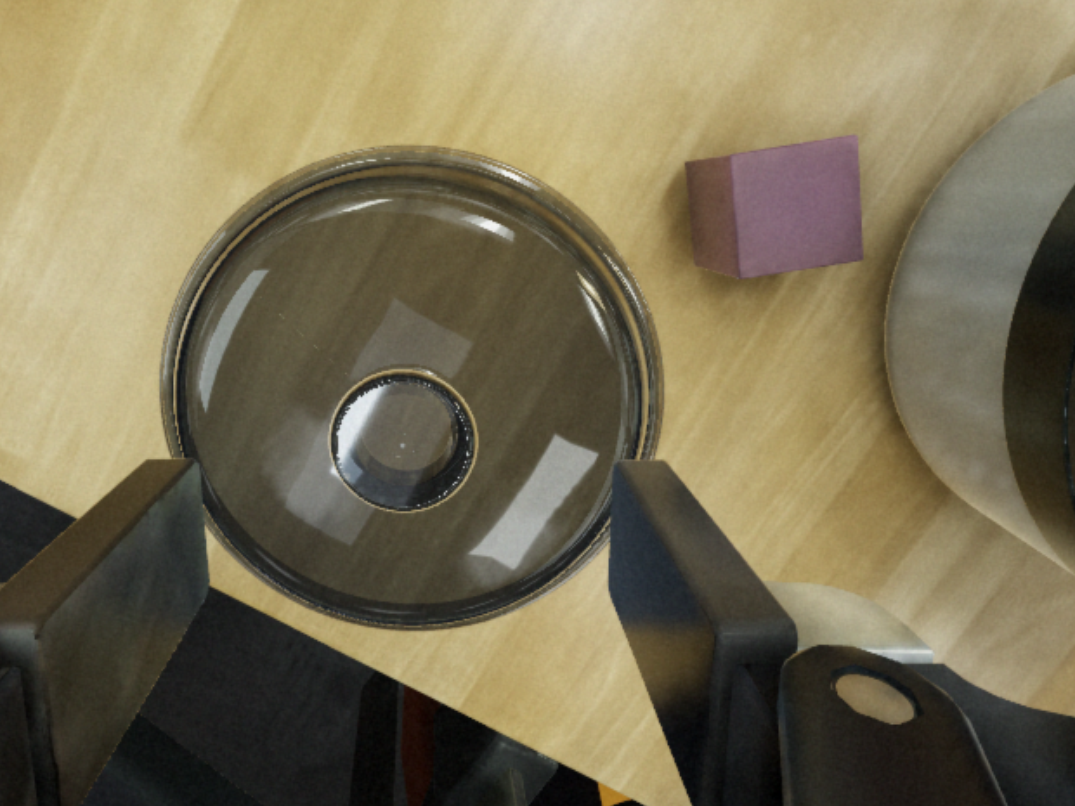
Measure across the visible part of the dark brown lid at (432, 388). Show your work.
True size ≈ 12.0 cm
Edge pixels: (159, 388), (663, 388)
Apparent size = 663 − 159 = 504 px
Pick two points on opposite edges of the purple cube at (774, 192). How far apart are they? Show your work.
True size ≈ 2.5 cm
Edge pixels: (768, 149), (786, 271)
Apparent size = √((786 − 768)² + (271 − 149)²) = 123 px
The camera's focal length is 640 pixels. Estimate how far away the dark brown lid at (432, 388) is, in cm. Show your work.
Depth = focal length × true size / apparent size = 640 × 12.0 / 504 = 15.2 cm
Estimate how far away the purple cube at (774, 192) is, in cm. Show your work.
Depth = focal length × true size / apparent size = 640 × 2.5 / 123 = 13.0 cm
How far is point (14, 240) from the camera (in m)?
0.159
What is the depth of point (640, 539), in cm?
7.7
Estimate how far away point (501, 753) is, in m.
0.200
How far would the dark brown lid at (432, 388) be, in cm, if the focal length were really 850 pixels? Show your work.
Depth = focal length × true size / apparent size = 850 × 12.0 / 504 = 20.2 cm
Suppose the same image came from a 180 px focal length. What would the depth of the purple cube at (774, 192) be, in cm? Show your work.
Depth = focal length × true size / apparent size = 180 × 2.5 / 123 = 3.7 cm
